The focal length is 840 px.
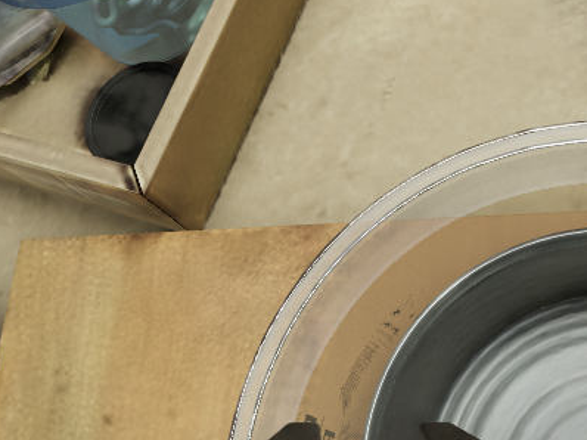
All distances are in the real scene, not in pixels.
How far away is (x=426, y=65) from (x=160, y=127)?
0.083 meters

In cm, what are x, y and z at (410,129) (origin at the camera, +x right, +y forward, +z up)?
(3.5, 25.0, 2.7)

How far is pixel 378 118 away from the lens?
256 millimetres

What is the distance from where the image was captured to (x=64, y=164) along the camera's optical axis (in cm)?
24.7

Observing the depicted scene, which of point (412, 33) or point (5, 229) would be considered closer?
point (412, 33)

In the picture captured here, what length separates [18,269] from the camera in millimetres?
258

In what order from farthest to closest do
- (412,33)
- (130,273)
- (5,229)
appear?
(5,229) > (412,33) > (130,273)

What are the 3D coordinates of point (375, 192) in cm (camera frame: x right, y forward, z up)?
(2.4, 24.6, 0.8)

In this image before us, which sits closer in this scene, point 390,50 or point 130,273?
point 130,273

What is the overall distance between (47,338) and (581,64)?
171 millimetres

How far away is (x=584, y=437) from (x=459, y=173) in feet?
0.224

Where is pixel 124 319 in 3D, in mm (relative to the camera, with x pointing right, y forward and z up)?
(-46, 236, -28)

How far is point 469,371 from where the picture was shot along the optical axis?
0.608 ft

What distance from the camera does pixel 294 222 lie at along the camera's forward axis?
25.3cm

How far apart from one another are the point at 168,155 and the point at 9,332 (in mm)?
71

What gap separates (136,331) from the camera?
0.233m

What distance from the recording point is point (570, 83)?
9.30 inches

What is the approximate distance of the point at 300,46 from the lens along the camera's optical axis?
27.8cm

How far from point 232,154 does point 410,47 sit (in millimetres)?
65

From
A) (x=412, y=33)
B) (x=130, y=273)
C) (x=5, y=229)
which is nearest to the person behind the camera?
(x=130, y=273)

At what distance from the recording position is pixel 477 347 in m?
0.184

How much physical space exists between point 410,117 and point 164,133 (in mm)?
72
